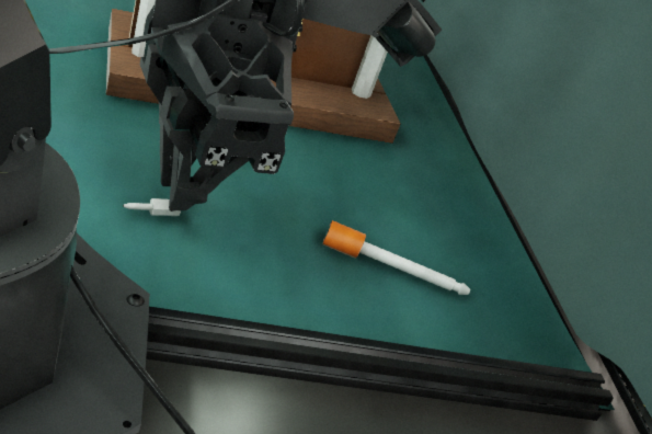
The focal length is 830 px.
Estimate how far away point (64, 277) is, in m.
0.328
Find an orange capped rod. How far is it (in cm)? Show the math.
Position in the image: (341, 235)
Edge pixels: (326, 232), (469, 291)
Size in pixels = sqrt((469 - 326)**2 + (291 - 232)**2) = 155 px
Real size ~ 10.1 cm
Distance from the camera = focal length * real size / size in pixels = 830 * 10.1 / 155 = 54.1 cm
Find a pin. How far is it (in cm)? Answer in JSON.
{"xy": [160, 204], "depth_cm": 51.9}
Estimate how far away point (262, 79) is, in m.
0.424
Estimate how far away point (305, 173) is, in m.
0.613
